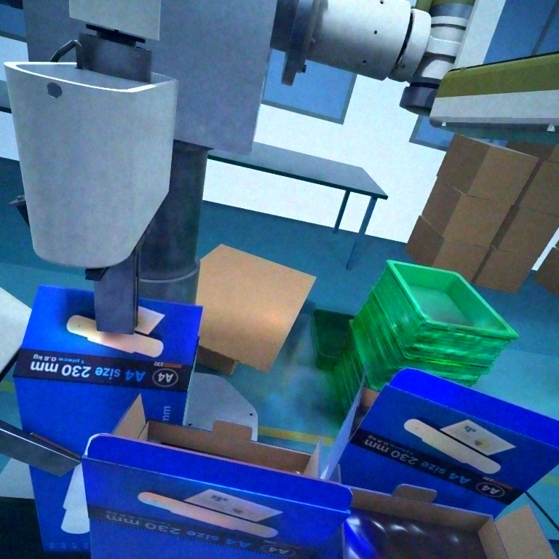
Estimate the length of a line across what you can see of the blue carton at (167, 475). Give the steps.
Real span ≈ 14.3 cm
Edges: (83, 475), (320, 475)
Apparent span = 320 - 83 = 237 px
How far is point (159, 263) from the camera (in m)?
0.576
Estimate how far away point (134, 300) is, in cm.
26.6
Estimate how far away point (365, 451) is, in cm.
28.8
